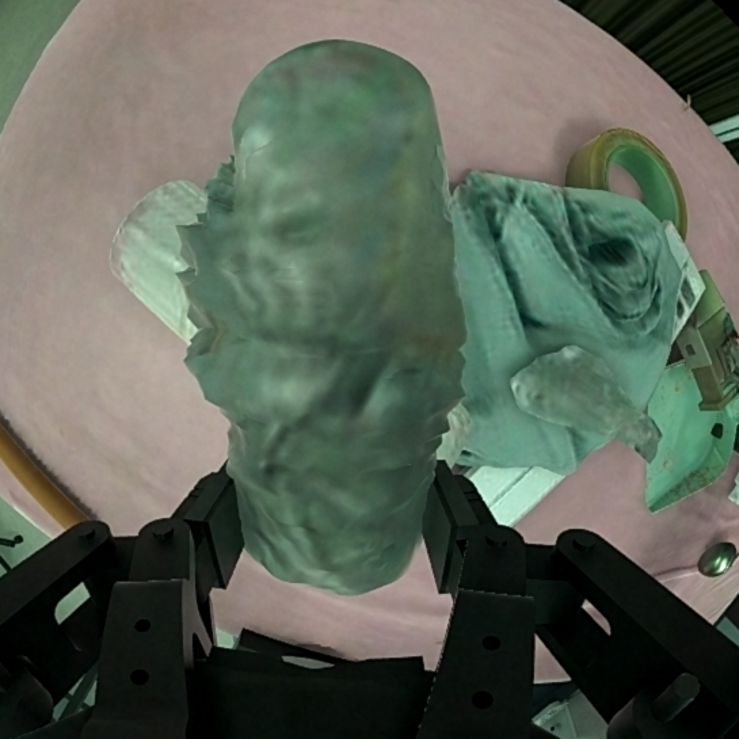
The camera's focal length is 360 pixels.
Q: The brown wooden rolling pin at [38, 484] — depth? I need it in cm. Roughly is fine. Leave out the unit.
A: 22
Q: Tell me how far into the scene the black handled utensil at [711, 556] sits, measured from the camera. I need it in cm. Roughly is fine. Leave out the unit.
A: 29
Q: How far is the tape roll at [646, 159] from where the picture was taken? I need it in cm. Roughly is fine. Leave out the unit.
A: 18
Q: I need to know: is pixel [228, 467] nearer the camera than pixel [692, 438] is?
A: yes
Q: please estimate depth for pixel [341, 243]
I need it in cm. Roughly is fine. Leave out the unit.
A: 6
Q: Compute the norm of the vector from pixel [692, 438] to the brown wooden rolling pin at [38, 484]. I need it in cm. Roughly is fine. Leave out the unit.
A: 65
